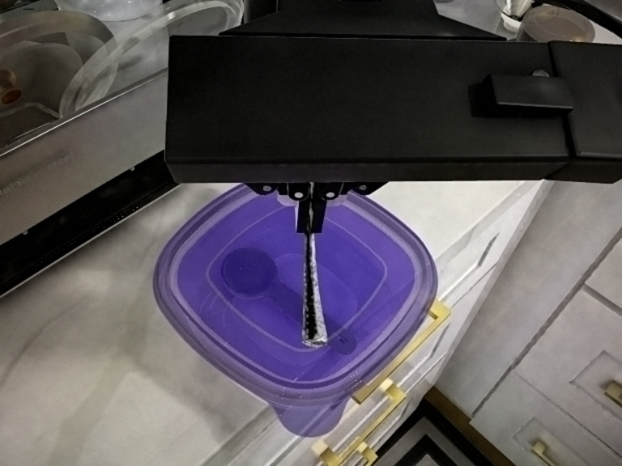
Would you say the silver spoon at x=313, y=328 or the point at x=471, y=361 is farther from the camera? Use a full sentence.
Ranking the silver spoon at x=313, y=328 and the point at x=471, y=361 by depth, the farther comes out as the point at x=471, y=361.
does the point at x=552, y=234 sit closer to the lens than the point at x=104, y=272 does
No
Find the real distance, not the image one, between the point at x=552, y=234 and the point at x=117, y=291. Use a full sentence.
Taking depth into account, the point at x=552, y=234 and the point at x=117, y=291 are 617 mm apart.
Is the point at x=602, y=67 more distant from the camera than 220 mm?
No
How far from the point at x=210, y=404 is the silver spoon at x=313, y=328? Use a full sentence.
The direct distance between the silver spoon at x=313, y=328 and the point at x=210, y=404 works out to 113 mm.
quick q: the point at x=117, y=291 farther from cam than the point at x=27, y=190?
Yes
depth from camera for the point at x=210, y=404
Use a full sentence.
Looking through the camera, the point at x=210, y=404 is about 369 mm away.
